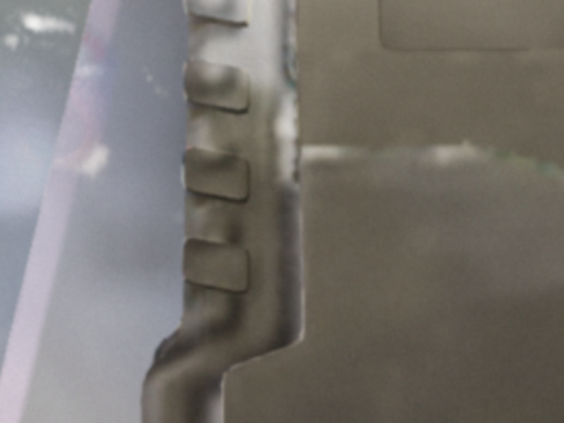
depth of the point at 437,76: 11.1 cm
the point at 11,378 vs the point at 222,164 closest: The point at 222,164
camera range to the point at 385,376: 10.6 cm
